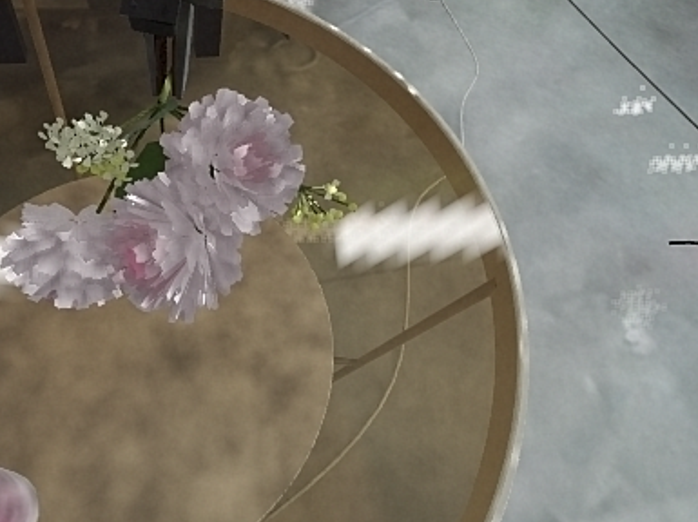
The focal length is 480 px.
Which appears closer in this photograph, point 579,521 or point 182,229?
point 182,229

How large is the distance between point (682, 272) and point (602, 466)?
50.3 centimetres

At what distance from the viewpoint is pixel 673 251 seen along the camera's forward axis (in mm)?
1165

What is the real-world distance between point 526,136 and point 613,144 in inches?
9.65

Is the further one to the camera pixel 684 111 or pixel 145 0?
pixel 684 111

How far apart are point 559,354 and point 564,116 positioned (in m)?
0.668

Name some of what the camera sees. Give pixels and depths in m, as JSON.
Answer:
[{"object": "pale pink flowers", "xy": [243, 165], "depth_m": 0.212}]

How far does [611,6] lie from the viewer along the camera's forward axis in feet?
5.485

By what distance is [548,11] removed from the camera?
1.549 metres

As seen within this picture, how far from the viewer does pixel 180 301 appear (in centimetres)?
21.1

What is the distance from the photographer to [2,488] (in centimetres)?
18.4

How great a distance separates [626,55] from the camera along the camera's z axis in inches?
60.38

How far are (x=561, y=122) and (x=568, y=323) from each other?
0.572m

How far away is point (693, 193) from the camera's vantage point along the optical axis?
1.285 m

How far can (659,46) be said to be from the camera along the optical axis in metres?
1.612

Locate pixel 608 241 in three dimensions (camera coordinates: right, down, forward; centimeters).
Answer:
(54.0, -5.3, 112.3)

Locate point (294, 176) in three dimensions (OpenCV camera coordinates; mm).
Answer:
(-27, -41, 221)

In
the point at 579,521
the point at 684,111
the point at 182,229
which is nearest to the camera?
the point at 182,229
